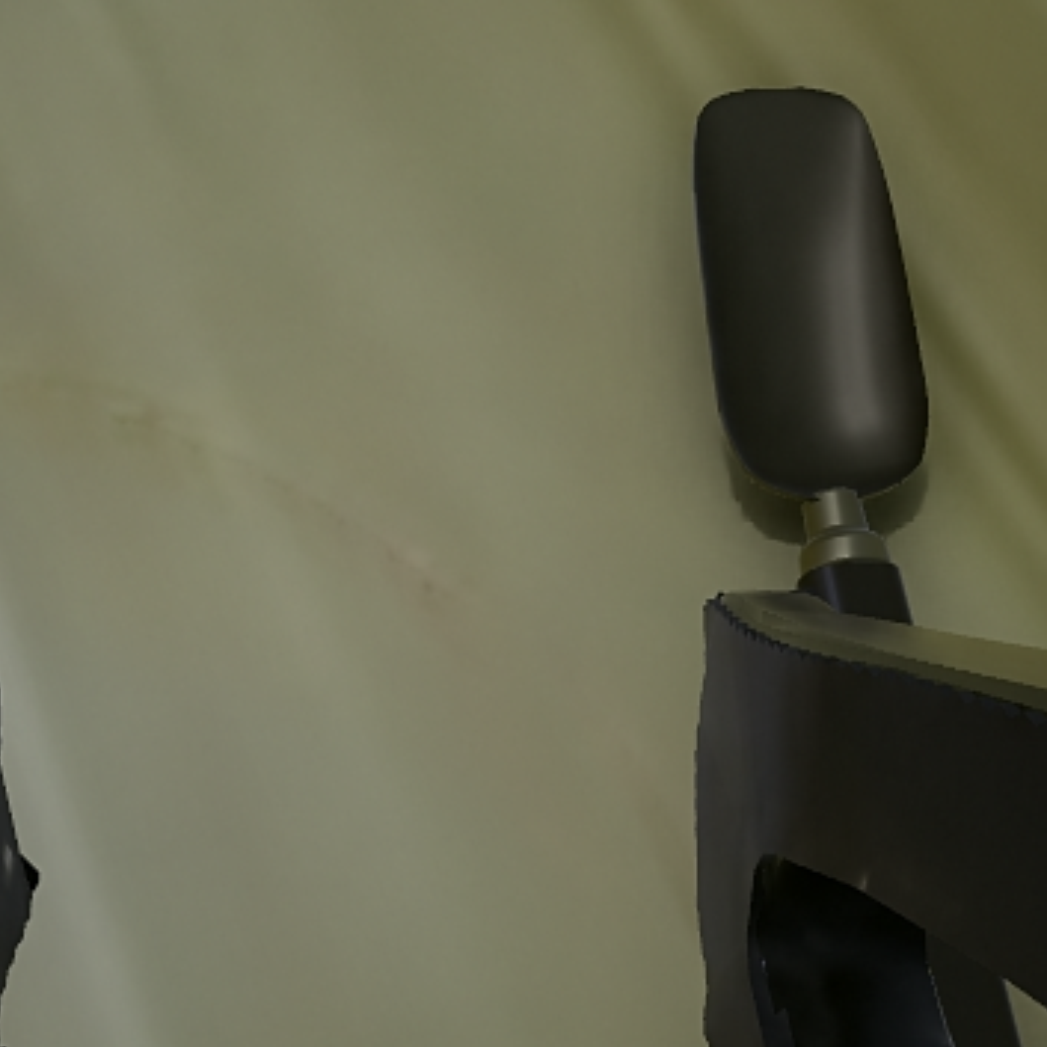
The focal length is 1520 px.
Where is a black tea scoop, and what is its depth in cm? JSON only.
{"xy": [772, 304], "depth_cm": 16.0}
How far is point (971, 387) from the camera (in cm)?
16.2
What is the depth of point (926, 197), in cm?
17.2
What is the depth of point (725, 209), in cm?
16.0
